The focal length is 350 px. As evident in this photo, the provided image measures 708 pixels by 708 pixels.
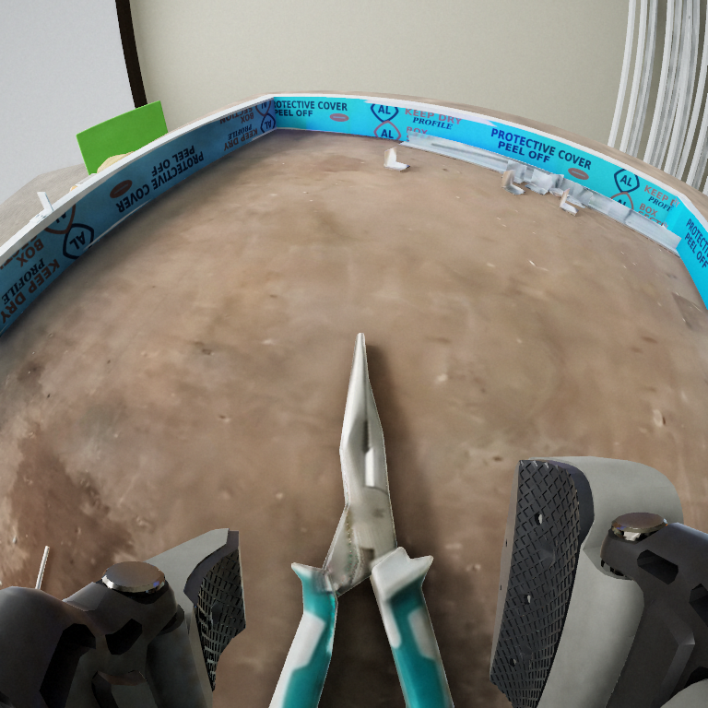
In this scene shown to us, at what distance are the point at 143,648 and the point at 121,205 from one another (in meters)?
0.353

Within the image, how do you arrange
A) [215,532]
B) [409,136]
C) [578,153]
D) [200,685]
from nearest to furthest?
[200,685] < [215,532] < [578,153] < [409,136]

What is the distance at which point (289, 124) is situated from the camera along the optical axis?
41.8cm

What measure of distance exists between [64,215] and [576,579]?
0.355 m

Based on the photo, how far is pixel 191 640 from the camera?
3.1 centimetres

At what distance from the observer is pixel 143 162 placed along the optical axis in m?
0.260

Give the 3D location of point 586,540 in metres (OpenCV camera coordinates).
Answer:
(0.033, 0.027, 0.037)

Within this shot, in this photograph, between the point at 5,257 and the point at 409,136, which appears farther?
the point at 409,136

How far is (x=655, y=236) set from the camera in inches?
10.89

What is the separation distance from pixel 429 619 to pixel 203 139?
445mm

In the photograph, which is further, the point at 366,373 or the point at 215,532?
the point at 366,373

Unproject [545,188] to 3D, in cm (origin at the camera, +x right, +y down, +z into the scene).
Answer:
(21.0, -18.2, 31.3)

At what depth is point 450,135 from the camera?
0.356m

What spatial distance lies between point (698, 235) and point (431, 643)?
422 mm

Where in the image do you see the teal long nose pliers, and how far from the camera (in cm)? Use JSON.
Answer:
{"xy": [348, 551], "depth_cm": 10.1}

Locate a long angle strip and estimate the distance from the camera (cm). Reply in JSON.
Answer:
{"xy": [472, 153], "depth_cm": 35.0}

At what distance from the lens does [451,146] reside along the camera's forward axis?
0.358 m

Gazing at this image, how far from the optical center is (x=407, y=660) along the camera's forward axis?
7.5 centimetres

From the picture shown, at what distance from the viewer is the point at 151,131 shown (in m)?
1.009
